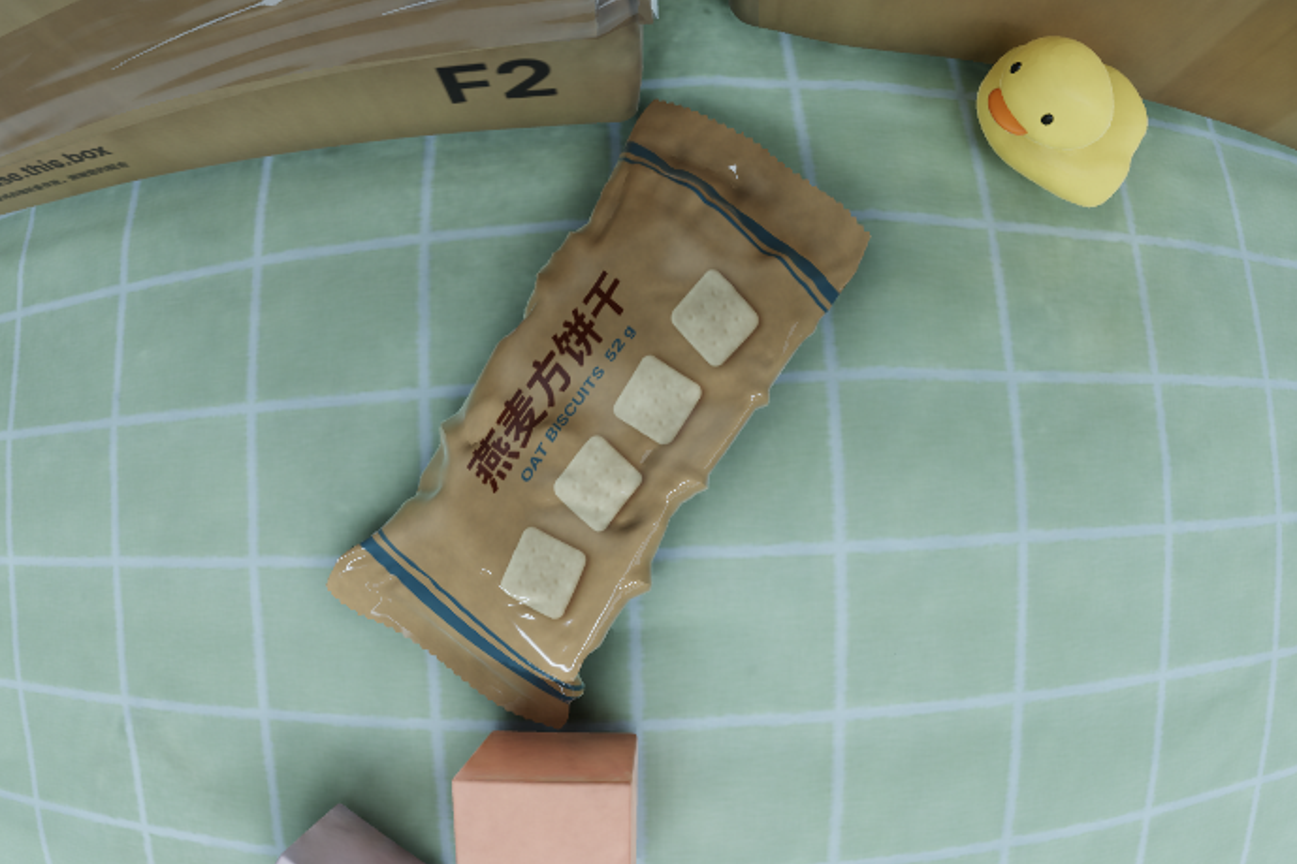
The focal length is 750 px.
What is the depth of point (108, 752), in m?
0.183
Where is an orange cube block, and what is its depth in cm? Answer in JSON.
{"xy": [576, 819], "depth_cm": 13.3}
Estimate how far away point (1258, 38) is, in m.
0.107
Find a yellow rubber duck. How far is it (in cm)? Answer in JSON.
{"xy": [1056, 85], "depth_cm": 12.2}
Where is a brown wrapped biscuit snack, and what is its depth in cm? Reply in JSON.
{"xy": [657, 249], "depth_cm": 15.1}
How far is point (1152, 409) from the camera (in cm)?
15.4
